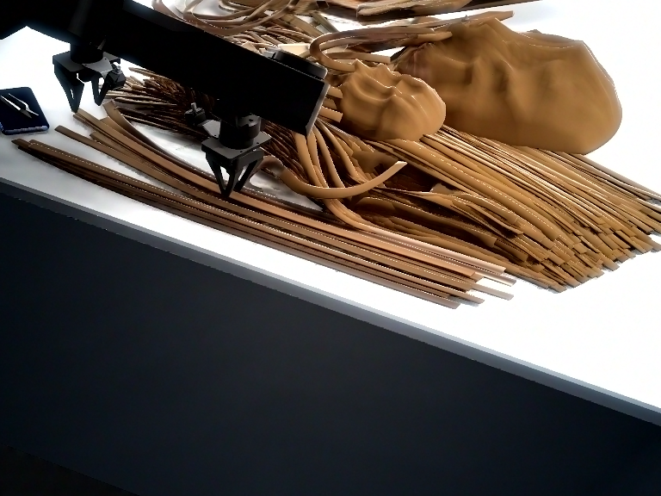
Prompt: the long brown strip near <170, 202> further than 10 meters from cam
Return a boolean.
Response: false

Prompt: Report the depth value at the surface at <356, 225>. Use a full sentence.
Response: From the viewpoint of this photo, the surface at <356, 225> is 4.30 meters away.

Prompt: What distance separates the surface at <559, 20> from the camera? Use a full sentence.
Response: From the viewpoint of this photo, the surface at <559, 20> is 5.05 meters away.

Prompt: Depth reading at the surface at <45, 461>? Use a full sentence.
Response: From where the picture was taken, the surface at <45, 461> is about 4.61 meters away.

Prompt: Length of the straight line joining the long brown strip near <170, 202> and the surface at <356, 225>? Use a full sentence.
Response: The real-world distance between the long brown strip near <170, 202> and the surface at <356, 225> is approximately 0.31 meters.

